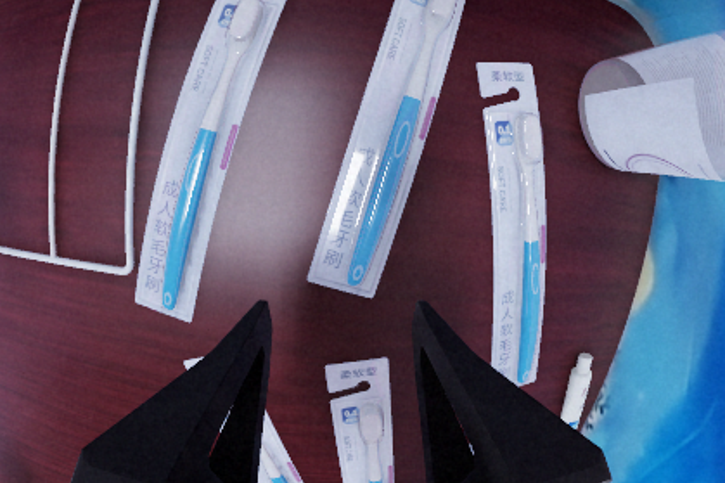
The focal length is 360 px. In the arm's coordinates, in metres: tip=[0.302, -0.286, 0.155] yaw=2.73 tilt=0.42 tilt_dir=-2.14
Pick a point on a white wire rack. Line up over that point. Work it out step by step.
White wire rack: pixel (64, 54)
Where the gripper would land: (331, 252)
Offset right in the image ≈ -0.172 m
Offset up in the image ≈ 0.129 m
Image right, in the arm's axes = (cos(yaw), sin(yaw)) = (cos(2.73), sin(2.73)) = (-0.916, 0.400)
Image up, in the arm's axes = (-sin(yaw), cos(yaw)) = (-0.400, -0.916)
Move = offset right · image right + offset up · image up = -0.172 · (-0.916, 0.400) + 0.129 · (-0.400, -0.916) = (0.106, -0.187) m
Target = tip + move = (0.302, -0.286) + (0.106, -0.187) = (0.408, -0.473) m
Distance to move = √(0.106² + (-0.187)²) = 0.215 m
Already lined up (within 0.02 m)? 0.215 ≥ 0.02, so no
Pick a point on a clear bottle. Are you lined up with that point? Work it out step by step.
Clear bottle: pixel (696, 90)
Where the gripper would land: (331, 252)
Offset right in the image ≈ 0.161 m
Offset up in the image ≈ 0.093 m
Image right, in the arm's axes = (cos(yaw), sin(yaw)) = (cos(2.73), sin(2.73)) = (-0.916, 0.400)
Image up, in the arm's axes = (-sin(yaw), cos(yaw)) = (-0.400, -0.916)
Move = offset right · image right + offset up · image up = 0.161 · (-0.916, 0.400) + 0.093 · (-0.400, -0.916) = (-0.185, -0.021) m
Target = tip + move = (0.302, -0.286) + (-0.185, -0.021) = (0.117, -0.307) m
Distance to move = √((-0.185)² + (-0.021)²) = 0.186 m
Lined up (within 0.02 m)? 0.186 ≥ 0.02, so no
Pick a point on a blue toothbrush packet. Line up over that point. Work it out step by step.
Blue toothbrush packet: pixel (196, 118)
Where the gripper would land: (331, 252)
Offset right in the image ≈ -0.074 m
Offset up in the image ≈ 0.076 m
Image right, in the arm's axes = (cos(yaw), sin(yaw)) = (cos(2.73), sin(2.73)) = (-0.916, 0.400)
Image up, in the arm's axes = (-sin(yaw), cos(yaw)) = (-0.400, -0.916)
Move = offset right · image right + offset up · image up = -0.074 · (-0.916, 0.400) + 0.076 · (-0.400, -0.916) = (0.037, -0.099) m
Target = tip + move = (0.302, -0.286) + (0.037, -0.099) = (0.339, -0.385) m
Distance to move = √(0.037² + (-0.099)²) = 0.106 m
Already lined up (within 0.02 m)? 0.106 ≥ 0.02, so no
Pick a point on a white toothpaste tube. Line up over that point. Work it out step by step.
White toothpaste tube: pixel (573, 402)
Where the gripper would land: (331, 252)
Offset right in the image ≈ 0.192 m
Offset up in the image ≈ -0.130 m
Image right, in the arm's axes = (cos(yaw), sin(yaw)) = (cos(2.73), sin(2.73)) = (-0.916, 0.400)
Image up, in the arm's axes = (-sin(yaw), cos(yaw)) = (-0.400, -0.916)
Move = offset right · image right + offset up · image up = 0.192 · (-0.916, 0.400) + (-0.130) · (-0.400, -0.916) = (-0.124, 0.196) m
Target = tip + move = (0.302, -0.286) + (-0.124, 0.196) = (0.178, -0.090) m
Distance to move = √((-0.124)² + 0.196²) = 0.232 m
Already lined up (within 0.02 m)? 0.232 ≥ 0.02, so no
